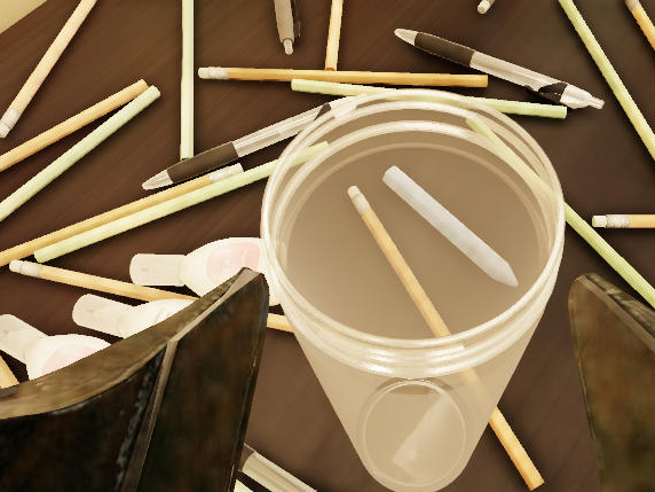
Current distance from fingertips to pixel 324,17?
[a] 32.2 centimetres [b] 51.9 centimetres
a
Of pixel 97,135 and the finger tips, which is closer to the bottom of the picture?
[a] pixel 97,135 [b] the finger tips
b
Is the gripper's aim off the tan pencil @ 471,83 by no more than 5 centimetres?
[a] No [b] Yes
a
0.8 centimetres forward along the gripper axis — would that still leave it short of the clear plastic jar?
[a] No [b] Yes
b
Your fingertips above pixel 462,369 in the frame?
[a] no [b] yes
b
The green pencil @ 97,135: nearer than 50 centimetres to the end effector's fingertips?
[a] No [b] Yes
b
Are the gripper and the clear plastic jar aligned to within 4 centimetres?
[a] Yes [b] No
a
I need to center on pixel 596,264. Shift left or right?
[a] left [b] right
b
